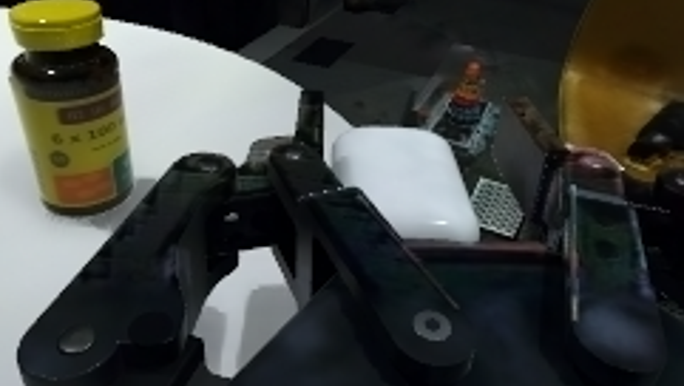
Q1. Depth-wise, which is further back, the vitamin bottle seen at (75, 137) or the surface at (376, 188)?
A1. the vitamin bottle seen at (75, 137)

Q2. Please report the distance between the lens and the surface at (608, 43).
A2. 112.3 centimeters

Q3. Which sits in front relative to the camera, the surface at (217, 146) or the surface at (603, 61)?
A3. the surface at (217, 146)

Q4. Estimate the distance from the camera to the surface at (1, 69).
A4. 42.9 centimeters

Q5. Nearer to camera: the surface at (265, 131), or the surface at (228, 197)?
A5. the surface at (228, 197)

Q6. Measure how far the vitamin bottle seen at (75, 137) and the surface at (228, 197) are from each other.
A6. 17.6 centimeters

